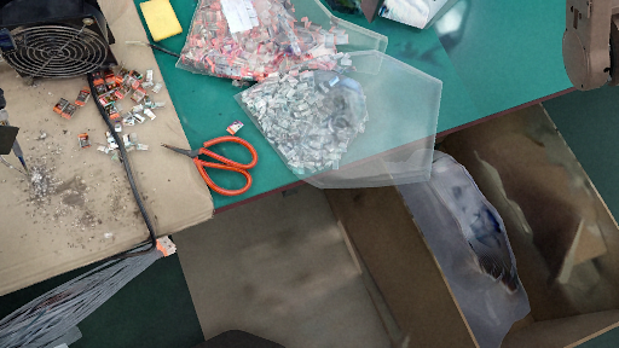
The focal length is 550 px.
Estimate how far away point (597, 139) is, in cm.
169.7
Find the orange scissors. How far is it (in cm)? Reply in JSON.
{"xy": [229, 167], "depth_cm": 69.4}
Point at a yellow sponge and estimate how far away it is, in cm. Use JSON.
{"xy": [162, 29], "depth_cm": 75.2}
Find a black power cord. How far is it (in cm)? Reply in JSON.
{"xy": [125, 160], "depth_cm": 67.1}
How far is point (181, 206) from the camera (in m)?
0.675
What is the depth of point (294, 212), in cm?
147.5
